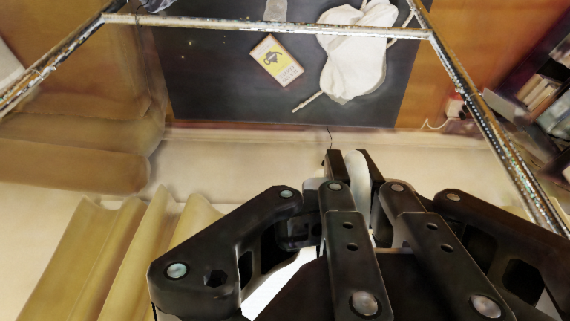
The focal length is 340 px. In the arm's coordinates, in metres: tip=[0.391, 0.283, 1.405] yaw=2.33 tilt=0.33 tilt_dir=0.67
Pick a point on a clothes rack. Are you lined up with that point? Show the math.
Clothes rack: at (528, 195)
Going straight down, the gripper lands: above the image
Offset right in the image: about 0.241 m
Offset up in the image: about -0.165 m
Image right, in the arm's axes = (cos(yaw), sin(yaw)) = (cos(2.33), sin(2.33)) = (-0.688, 0.725)
Image up, in the arm's axes = (-sin(yaw), cos(yaw)) = (-0.725, -0.688)
Move = offset right * image right + offset up * image up = 0.241 * (-0.688, 0.725) + (-0.165) * (-0.725, -0.688) = (-0.046, 0.288) m
Goal = tip + move = (0.391, 0.283) + (-0.046, 0.288) = (0.345, 0.571) m
Distance to move = sqrt((-0.046)^2 + 0.288^2) = 0.292 m
Lined up (within 0.02 m)? 0.292 >= 0.02, so no
